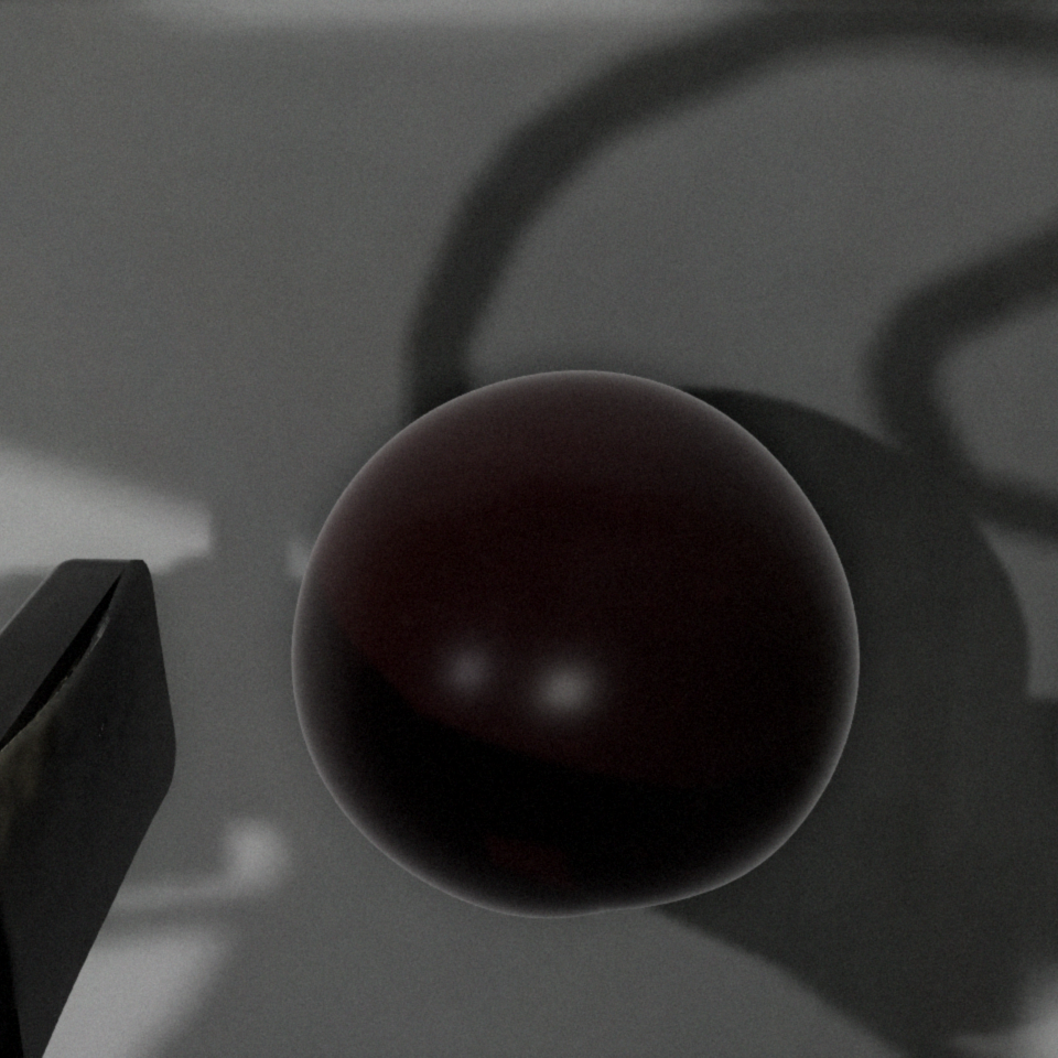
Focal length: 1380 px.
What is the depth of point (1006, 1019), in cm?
18.8
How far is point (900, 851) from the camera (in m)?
0.177
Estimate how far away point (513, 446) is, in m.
0.120
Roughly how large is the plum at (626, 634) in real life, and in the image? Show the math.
Physical span ≈ 5.1 cm
Edge pixels: (292, 681), (852, 604)
Span in the image = √((852 − 292)² + (681 − 604)²) = 565 px
